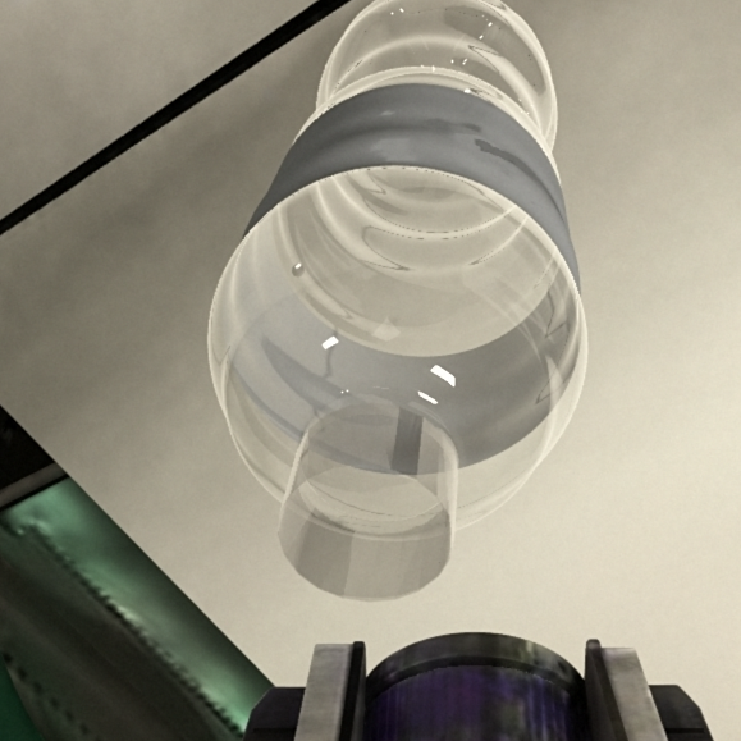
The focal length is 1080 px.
I'm trying to aim at the clear plastic bottle @ (375, 383) — tell me the sideways and up/down shift. (Unit: centimeters)
1.5 cm to the left and 3.5 cm up
Along the gripper's forward direction, how far do the fingertips have left to the clear plastic bottle @ (375, 383), in centimeters?
approximately 3.8 cm
